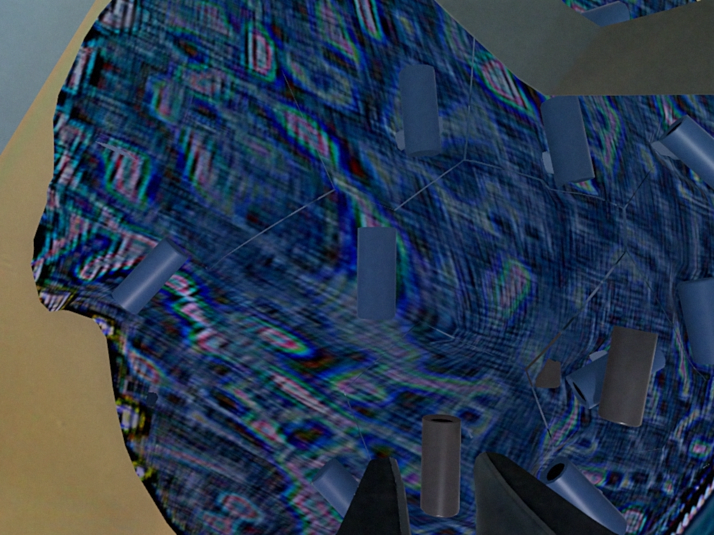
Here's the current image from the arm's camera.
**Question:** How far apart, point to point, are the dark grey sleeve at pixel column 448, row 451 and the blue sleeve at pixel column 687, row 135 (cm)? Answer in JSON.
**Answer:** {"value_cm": 9.9}

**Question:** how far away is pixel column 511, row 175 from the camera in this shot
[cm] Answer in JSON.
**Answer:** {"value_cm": 12.5}

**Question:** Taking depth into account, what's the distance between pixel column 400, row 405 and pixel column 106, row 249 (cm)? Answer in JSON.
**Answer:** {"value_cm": 8.8}

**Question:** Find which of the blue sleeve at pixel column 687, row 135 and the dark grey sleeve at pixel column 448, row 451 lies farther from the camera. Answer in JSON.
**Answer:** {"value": "blue sleeve"}

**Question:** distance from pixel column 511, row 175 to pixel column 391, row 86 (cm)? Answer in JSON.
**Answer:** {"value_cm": 3.7}

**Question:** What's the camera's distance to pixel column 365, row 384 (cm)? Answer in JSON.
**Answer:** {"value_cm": 12.8}

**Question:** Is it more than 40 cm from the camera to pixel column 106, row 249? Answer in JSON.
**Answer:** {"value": false}

